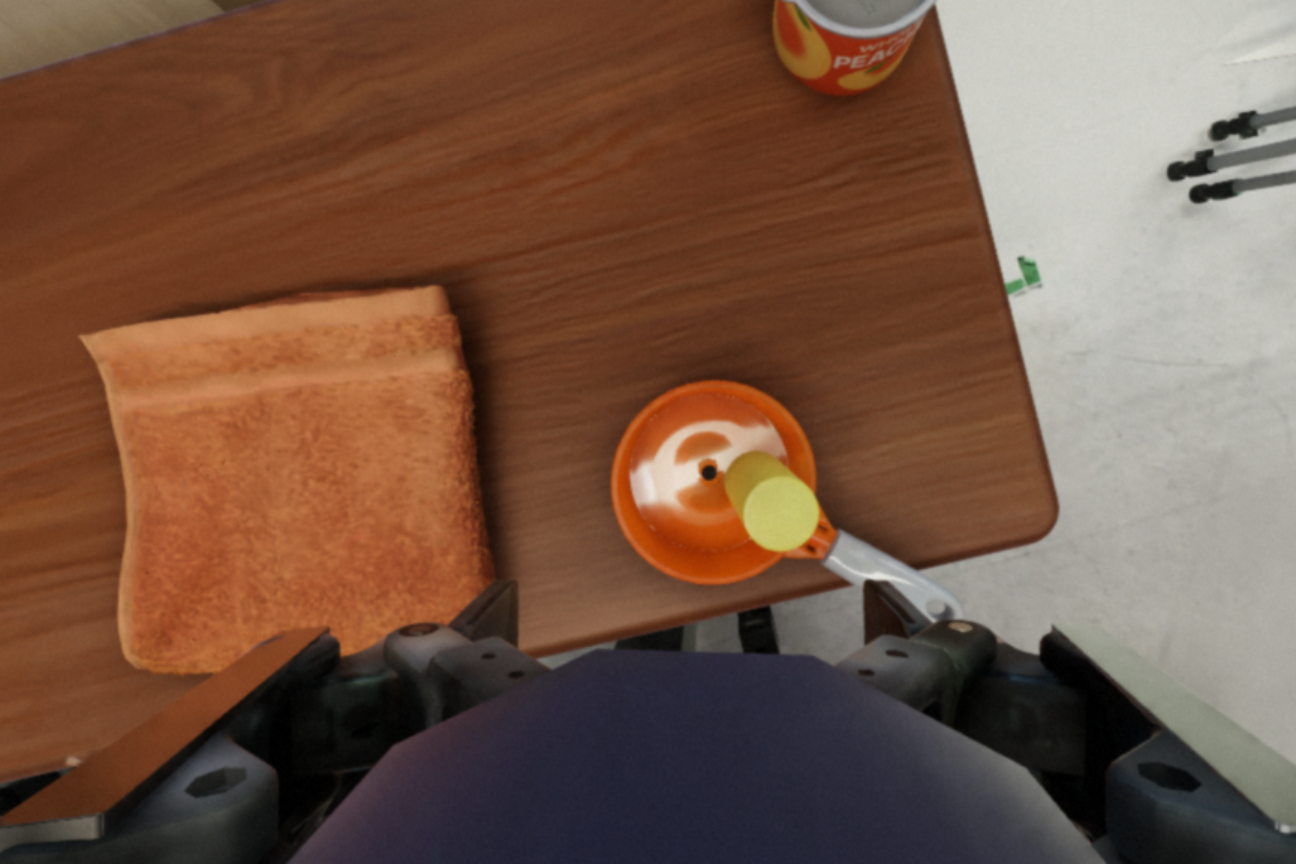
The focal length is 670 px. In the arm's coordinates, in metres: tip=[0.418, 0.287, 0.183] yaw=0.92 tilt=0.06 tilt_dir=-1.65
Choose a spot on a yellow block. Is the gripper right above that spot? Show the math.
Yellow block: pixel (784, 518)
Spot straight below the gripper: (704, 507)
Error right in the image ≈ 0.032 m
Error up in the image ≈ 0.007 m
Image right, in the arm's axes = (cos(yaw), sin(yaw)) = (cos(0.92), sin(0.92)) = (0.606, 0.796)
Image up, in the arm's axes = (-sin(yaw), cos(yaw)) = (-0.796, 0.606)
Move = error right * image right + error up * image up = 0.032 * (0.606, 0.796) + 0.007 * (-0.796, 0.606) = (0.014, 0.030) m
New position = tip + move = (0.418, 0.287) + (0.014, 0.030) = (0.432, 0.317) m
Distance to move = sqrt(0.014^2 + 0.030^2) = 0.033 m
Lined up (within 0.02 m)? 0.033 >= 0.02, so no
